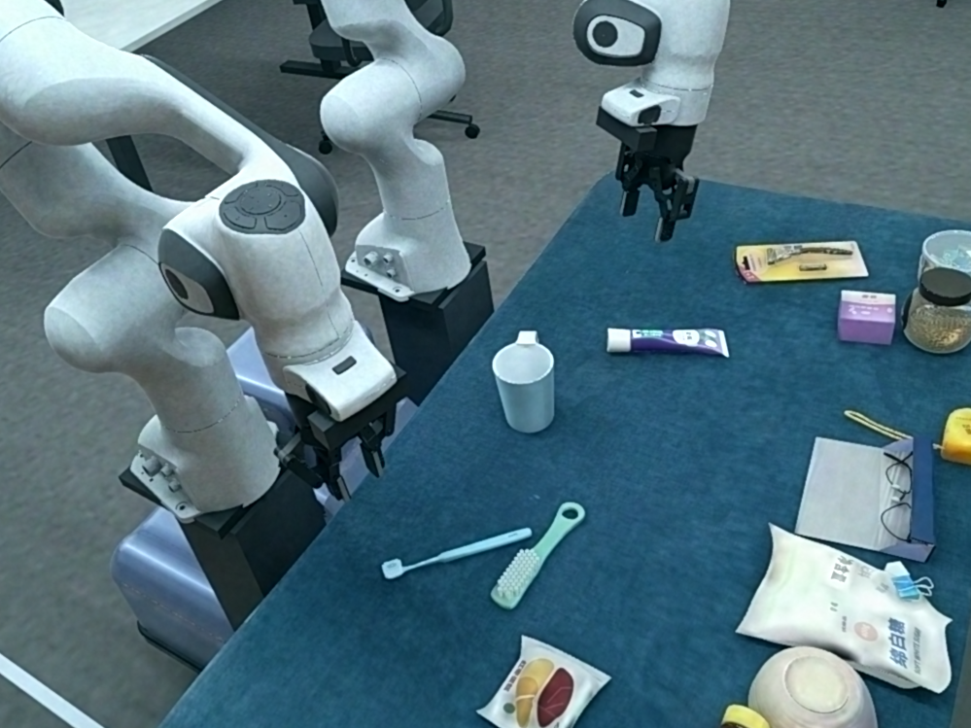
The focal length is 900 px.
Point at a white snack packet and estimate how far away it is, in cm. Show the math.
Pixel: (553, 699)
Edge pixels: (509, 675), (578, 716)
Span in pixels = √((578 - 509)² + (716 - 675)²) = 80 px
Actual span ≈ 7.9 cm
Depth = focal length × actual span / span in pixels = 900 × 7.9 / 80 = 88.9 cm
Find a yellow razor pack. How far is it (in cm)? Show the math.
Pixel: (845, 253)
Edge pixels: (733, 265), (861, 257)
Span in pixels = √((861 - 733)² + (265 - 257)²) = 128 px
Actual span ≈ 18.9 cm
Depth = focal length × actual span / span in pixels = 900 × 18.9 / 128 = 132.9 cm
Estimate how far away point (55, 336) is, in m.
0.966
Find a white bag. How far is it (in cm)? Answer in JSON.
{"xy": [833, 607], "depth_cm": 91.8}
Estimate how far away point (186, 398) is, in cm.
109.2
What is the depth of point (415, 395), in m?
1.685
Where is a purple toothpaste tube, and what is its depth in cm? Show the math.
Pixel: (712, 340)
Edge pixels: (629, 338), (725, 342)
Span in pixels = √((725 - 629)² + (342 - 338)²) = 96 px
Actual span ≈ 13.8 cm
Depth = focal length × actual span / span in pixels = 900 × 13.8 / 96 = 129.4 cm
